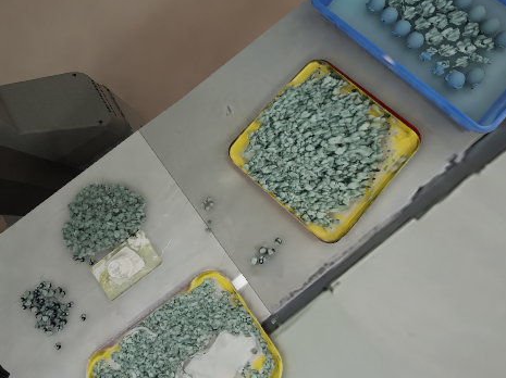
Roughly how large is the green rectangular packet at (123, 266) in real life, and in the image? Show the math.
Actual size ≈ 10.7 cm
Edge pixels: (100, 284), (152, 245)
Size in the image = √((152 − 100)² + (284 − 245)²) = 65 px
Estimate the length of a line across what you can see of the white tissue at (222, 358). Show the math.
Actual size ≈ 5.7 cm
Edge pixels: (211, 346), (236, 373)
Size in the image = √((236 − 211)² + (373 − 346)²) = 37 px
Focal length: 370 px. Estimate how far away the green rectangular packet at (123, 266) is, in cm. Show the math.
Depth = focal length × actual size ÷ size in the image = 370 × 10.7 ÷ 65 = 60.9 cm
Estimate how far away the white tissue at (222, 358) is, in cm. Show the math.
Depth = focal length × actual size ÷ size in the image = 370 × 5.7 ÷ 37 = 57.0 cm
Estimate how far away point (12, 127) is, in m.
0.974
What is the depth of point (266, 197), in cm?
63.2
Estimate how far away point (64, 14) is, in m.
1.598
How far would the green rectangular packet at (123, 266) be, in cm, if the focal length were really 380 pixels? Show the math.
Depth = focal length × actual size ÷ size in the image = 380 × 10.7 ÷ 65 = 62.6 cm
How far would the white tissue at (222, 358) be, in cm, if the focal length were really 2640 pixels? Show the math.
Depth = focal length × actual size ÷ size in the image = 2640 × 5.7 ÷ 37 = 406.7 cm
